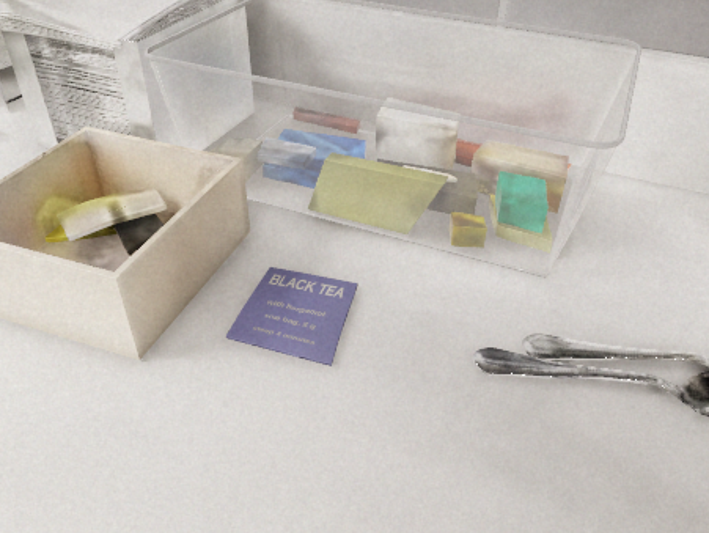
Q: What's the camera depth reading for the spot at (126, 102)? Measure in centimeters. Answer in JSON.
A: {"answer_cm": 49.0}
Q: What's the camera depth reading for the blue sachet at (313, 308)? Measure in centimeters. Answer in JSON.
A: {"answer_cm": 39.7}
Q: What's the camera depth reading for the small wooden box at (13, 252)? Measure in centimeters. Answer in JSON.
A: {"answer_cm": 34.2}
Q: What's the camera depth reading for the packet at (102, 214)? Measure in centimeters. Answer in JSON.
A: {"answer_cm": 43.2}
